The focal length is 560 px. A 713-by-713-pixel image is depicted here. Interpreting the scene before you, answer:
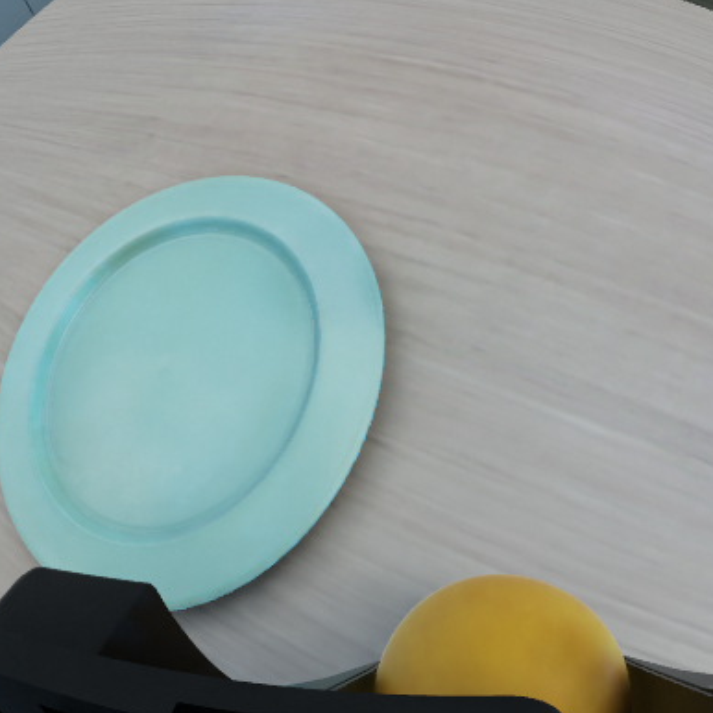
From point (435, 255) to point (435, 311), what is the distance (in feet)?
0.111

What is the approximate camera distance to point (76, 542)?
9.72 inches

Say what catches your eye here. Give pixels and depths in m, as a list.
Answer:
- plate [178,477]: 0.258 m

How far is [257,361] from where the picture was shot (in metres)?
0.276

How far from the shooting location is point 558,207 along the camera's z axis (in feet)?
0.940

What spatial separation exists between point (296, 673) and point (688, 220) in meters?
0.302

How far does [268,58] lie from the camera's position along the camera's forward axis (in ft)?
1.349

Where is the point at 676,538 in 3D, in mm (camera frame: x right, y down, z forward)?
(132, 76, 199)

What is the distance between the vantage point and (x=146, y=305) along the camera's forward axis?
310 millimetres

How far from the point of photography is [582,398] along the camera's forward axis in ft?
0.777

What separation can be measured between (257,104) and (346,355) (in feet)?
0.764

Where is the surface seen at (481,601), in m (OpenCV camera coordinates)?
(0.027, 0.056, 0.119)

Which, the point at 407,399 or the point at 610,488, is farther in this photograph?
the point at 407,399

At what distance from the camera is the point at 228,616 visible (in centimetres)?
22.9

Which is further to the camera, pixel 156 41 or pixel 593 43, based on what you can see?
pixel 156 41

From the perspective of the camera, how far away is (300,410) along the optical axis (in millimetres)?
258

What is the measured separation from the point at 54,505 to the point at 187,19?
1.521 ft

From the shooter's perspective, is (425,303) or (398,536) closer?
(398,536)
